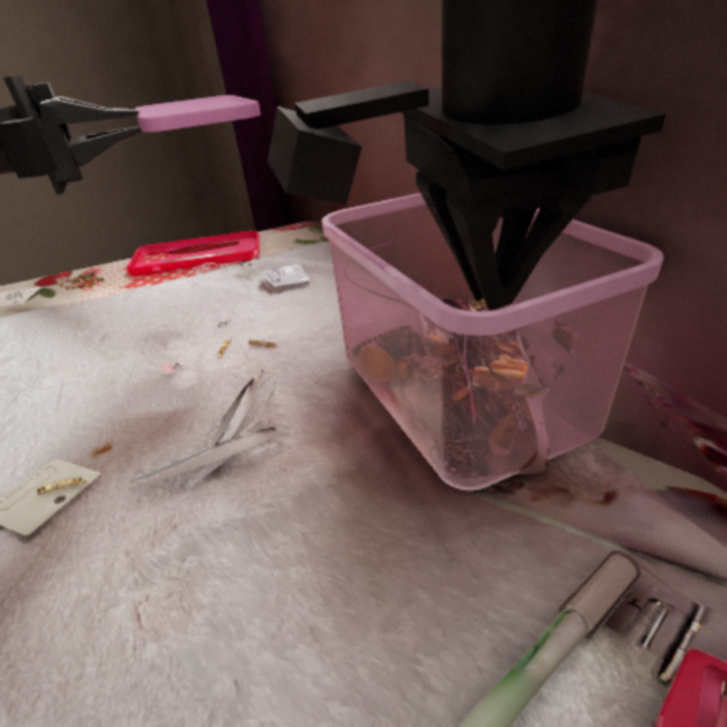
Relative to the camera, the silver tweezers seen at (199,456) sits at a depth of 0.266 m.
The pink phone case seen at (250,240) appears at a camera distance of 0.612 m.
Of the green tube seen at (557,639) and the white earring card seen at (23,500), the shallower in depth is the green tube.
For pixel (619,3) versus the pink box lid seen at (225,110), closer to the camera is pixel (619,3).
